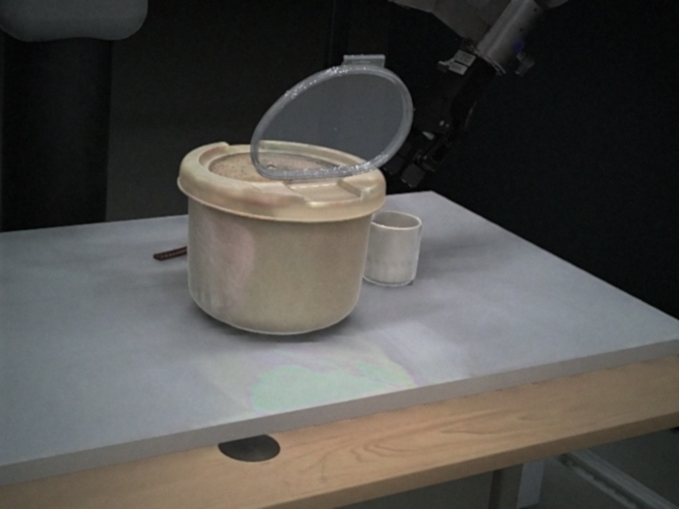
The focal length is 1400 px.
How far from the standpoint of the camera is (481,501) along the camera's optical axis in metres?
1.646

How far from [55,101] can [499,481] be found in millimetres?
681

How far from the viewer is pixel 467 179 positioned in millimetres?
3253

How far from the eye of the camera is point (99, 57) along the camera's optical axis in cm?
164.7

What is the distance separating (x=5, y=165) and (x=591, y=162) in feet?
4.933

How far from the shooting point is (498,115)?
311.5 cm

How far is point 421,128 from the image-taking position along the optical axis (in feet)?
4.845

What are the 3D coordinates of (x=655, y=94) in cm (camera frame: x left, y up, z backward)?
(-60.6, 30.8, -268.8)

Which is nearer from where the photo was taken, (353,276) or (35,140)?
(353,276)

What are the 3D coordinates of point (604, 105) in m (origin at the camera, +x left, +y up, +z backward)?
(-0.532, 0.299, -2.816)

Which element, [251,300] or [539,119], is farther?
[539,119]

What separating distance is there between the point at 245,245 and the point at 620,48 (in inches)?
64.21

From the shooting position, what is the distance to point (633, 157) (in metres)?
2.768

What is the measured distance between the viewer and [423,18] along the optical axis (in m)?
3.302

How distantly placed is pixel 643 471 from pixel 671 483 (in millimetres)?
61

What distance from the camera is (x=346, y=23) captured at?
3.172m

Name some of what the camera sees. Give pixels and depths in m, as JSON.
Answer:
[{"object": "clear container lid", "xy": [339, 112], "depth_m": 1.260}]

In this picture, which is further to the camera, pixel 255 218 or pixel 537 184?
pixel 537 184
